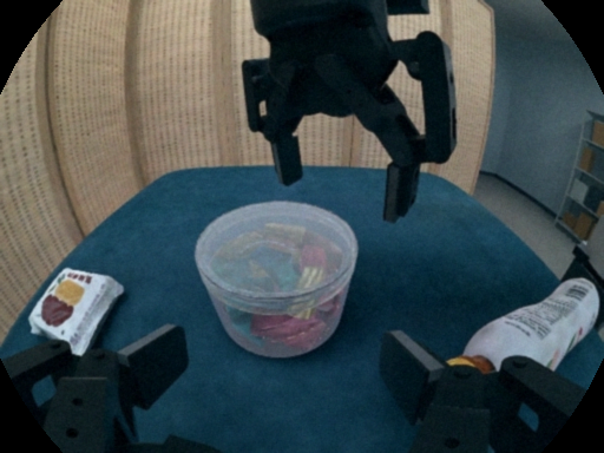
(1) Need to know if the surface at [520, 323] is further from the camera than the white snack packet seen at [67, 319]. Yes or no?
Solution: No
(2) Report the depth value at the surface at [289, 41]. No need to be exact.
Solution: 10cm
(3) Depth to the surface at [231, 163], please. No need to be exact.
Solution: 89cm
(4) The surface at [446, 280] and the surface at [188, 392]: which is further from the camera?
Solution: The surface at [446, 280]
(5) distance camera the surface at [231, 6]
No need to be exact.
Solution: 54cm
